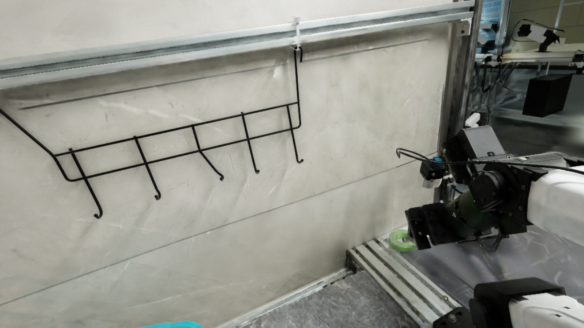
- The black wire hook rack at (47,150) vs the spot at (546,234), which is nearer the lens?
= black wire hook rack at (47,150)
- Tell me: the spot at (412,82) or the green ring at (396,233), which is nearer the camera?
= spot at (412,82)
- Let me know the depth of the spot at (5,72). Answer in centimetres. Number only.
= 29
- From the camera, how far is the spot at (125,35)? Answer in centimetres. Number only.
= 34
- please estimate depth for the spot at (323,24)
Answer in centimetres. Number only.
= 39
